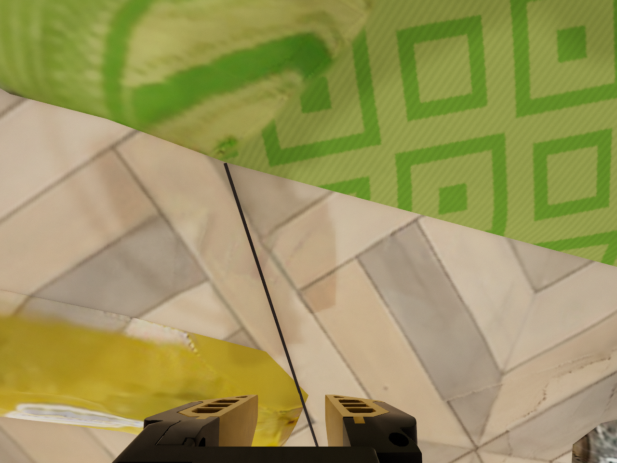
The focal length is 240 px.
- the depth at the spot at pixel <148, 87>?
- 17 cm
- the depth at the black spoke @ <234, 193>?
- 18 cm
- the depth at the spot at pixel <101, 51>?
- 16 cm
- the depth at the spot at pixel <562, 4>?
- 17 cm
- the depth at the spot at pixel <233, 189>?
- 18 cm
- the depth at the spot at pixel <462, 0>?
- 17 cm
